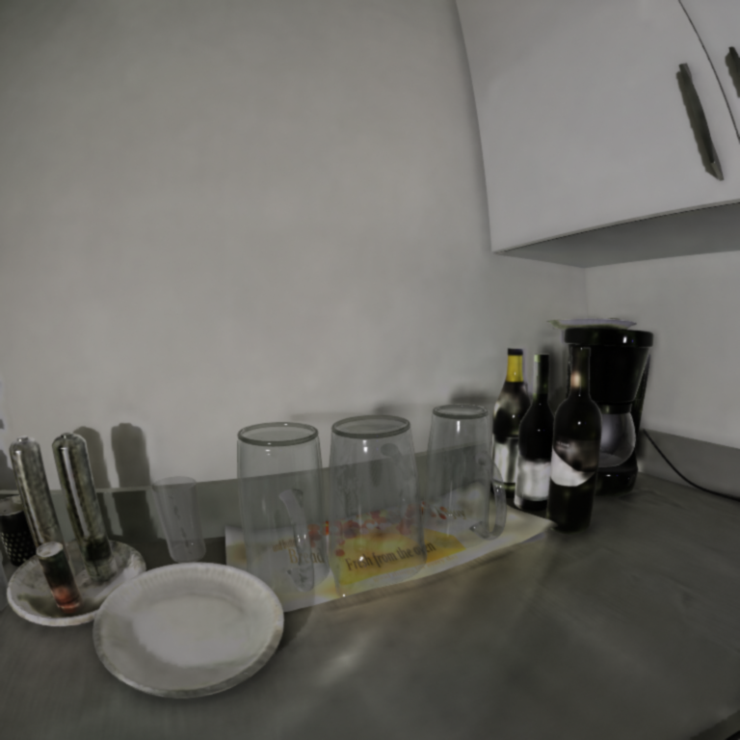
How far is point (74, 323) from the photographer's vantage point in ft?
1.598

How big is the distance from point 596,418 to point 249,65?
2.877 feet

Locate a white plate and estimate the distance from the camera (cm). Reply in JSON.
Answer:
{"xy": [202, 607], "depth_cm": 38.5}

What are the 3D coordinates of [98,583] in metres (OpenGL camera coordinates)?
(-0.390, -0.307, -0.393)

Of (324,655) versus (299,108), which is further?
(299,108)

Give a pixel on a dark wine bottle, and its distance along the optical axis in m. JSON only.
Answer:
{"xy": [571, 518], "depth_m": 0.532}

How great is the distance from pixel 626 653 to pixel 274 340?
0.659m

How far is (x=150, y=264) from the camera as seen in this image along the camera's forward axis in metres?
0.529

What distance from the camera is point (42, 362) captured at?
0.468 metres

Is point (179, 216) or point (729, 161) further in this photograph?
point (179, 216)

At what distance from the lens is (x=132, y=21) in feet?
1.418

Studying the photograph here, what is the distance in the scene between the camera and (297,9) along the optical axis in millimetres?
554

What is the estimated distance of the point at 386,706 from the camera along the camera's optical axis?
0.843 ft

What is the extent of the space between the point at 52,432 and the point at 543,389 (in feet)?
2.809

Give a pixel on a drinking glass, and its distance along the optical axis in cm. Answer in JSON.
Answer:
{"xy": [284, 493], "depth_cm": 42.2}

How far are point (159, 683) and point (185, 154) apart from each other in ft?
2.424

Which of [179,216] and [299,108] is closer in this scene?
[179,216]

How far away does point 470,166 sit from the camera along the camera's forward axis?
2.401 feet

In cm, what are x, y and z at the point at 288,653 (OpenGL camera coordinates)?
(-8.8, -30.8, -32.9)

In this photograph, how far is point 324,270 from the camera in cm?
63.7
